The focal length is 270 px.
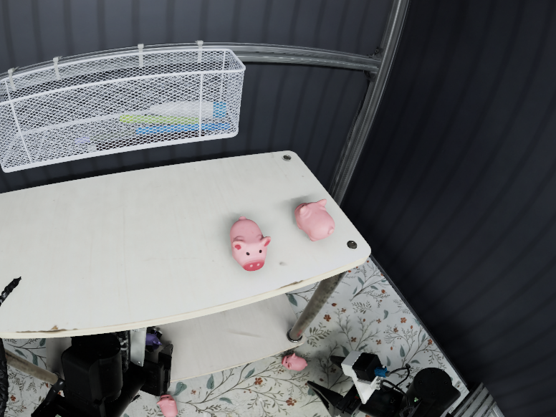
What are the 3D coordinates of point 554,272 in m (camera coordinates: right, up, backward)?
(0.496, -0.133, -0.288)

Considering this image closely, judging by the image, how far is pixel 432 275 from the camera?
0.573 m

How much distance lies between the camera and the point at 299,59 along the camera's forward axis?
0.442 metres

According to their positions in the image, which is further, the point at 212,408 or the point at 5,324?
the point at 212,408

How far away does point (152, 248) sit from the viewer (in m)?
0.228

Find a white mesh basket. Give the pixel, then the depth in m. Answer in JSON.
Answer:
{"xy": [101, 152], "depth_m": 0.304}

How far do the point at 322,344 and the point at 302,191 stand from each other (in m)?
0.377

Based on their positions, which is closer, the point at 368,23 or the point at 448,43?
the point at 448,43

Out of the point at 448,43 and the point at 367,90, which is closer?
the point at 448,43

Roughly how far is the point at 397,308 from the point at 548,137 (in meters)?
0.510

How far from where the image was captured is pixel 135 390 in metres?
0.263

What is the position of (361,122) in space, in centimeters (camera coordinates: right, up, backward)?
(21.7, 21.8, -64.4)

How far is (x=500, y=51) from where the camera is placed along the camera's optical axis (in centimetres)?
29.7

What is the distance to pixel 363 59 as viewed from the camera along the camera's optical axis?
498mm

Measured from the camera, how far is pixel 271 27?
1.312 feet

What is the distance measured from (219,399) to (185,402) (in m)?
0.063

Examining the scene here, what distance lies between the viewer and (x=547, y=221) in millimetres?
297

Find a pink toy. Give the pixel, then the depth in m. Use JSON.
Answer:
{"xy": [324, 226], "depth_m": 0.251}

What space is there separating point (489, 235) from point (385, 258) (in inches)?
13.40
